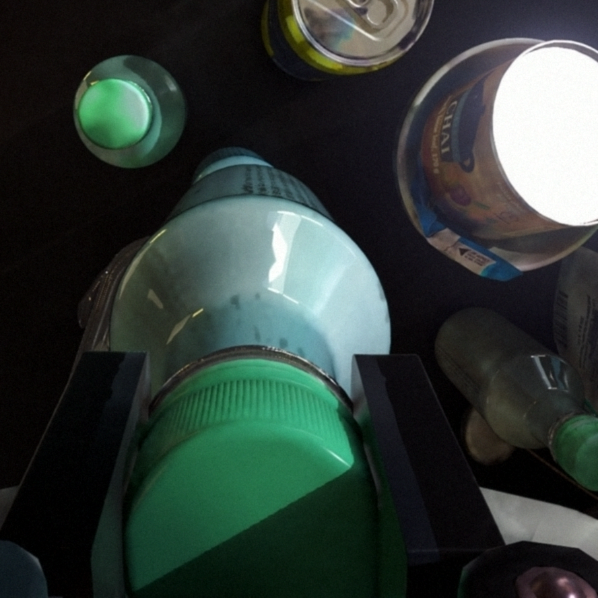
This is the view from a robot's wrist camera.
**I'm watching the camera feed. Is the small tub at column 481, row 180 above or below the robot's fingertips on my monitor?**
above

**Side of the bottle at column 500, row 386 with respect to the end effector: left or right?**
right

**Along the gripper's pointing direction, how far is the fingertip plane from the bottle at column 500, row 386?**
264 mm

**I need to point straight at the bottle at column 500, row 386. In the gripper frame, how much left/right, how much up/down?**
right by 116 mm / down by 127 mm

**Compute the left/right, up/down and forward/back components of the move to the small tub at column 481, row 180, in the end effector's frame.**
right by 104 mm / down by 33 mm / forward by 282 mm

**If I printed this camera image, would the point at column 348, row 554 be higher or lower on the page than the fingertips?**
lower

